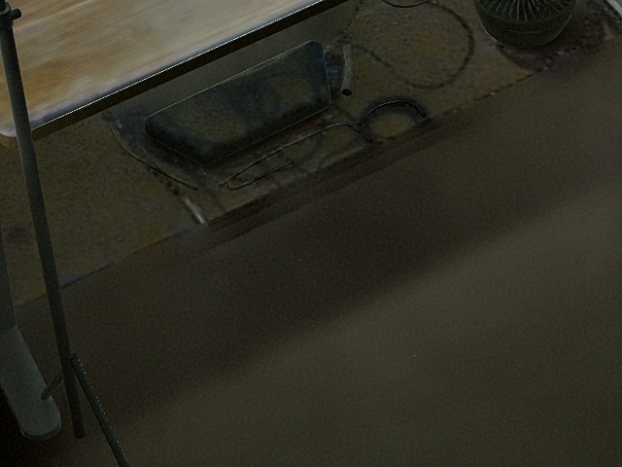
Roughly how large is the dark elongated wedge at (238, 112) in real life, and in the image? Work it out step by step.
True size ~ 35.2 cm
Opposite edges: (166, 146), (326, 71)
Apparent size = sqrt((326 - 166)**2 + (146 - 71)**2) = 177 px
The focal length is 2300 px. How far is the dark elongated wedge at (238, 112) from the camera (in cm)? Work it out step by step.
Depth = focal length * true size / apparent size = 2300 * 35.2 / 177 = 457.4 cm
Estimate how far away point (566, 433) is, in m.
4.028
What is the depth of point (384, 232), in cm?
430.5
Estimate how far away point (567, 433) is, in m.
4.028
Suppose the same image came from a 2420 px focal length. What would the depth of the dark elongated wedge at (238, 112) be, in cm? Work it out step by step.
Depth = focal length * true size / apparent size = 2420 * 35.2 / 177 = 481.3 cm
